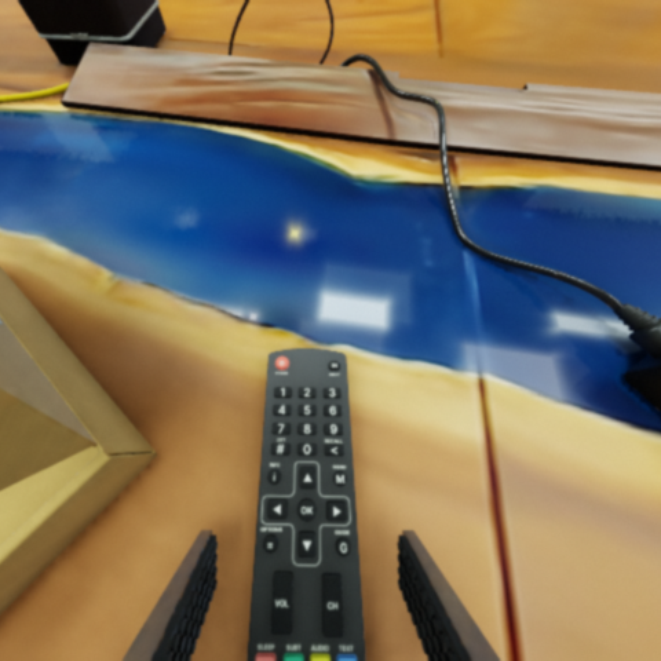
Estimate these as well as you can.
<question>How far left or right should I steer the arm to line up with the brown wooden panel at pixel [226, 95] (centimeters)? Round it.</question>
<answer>Left: 9 centimeters.</answer>
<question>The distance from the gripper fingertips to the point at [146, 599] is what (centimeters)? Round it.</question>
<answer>9 centimeters.</answer>
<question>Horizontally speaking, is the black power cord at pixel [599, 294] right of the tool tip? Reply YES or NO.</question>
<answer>YES.</answer>
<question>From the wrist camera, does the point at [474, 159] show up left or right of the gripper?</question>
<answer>Right.</answer>
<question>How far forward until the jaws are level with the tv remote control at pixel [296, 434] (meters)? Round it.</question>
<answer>0.03 meters.</answer>
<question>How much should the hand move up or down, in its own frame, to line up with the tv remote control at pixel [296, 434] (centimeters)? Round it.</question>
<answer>Up: 4 centimeters.</answer>
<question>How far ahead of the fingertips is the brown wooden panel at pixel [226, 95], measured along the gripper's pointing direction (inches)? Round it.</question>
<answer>6 inches.</answer>
